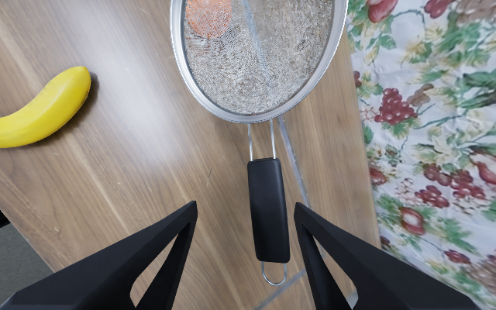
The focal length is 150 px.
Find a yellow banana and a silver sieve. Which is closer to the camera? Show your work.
Yellow banana: pixel (70, 90), depth ≈ 20.2 cm
Silver sieve: pixel (271, 210), depth ≈ 13.2 cm
Depths: 13.2 < 20.2
Closer to the camera: silver sieve
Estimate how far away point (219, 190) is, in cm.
32.3
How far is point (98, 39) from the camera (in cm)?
22.9
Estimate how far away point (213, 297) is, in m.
0.34
